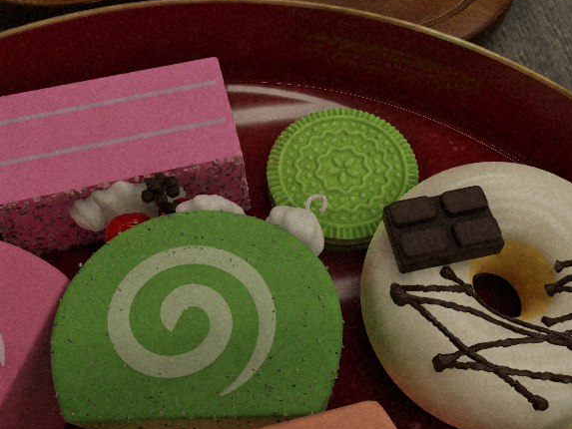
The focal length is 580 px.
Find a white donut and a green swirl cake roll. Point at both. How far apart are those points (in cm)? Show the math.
White donut: at (472, 361), depth ≈ 12.2 cm
Green swirl cake roll: at (198, 339), depth ≈ 11.8 cm
Gap in the image plane ≈ 5.7 cm
Depth gap = 12.2 - 11.8 = 0.4 cm
Straight-line distance = √(gap in the image plane² + depth gap²) = √(5.7² + 0.4²) = 5.7 cm
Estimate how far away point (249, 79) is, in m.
0.189
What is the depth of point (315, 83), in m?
0.189
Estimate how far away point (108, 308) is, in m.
0.120
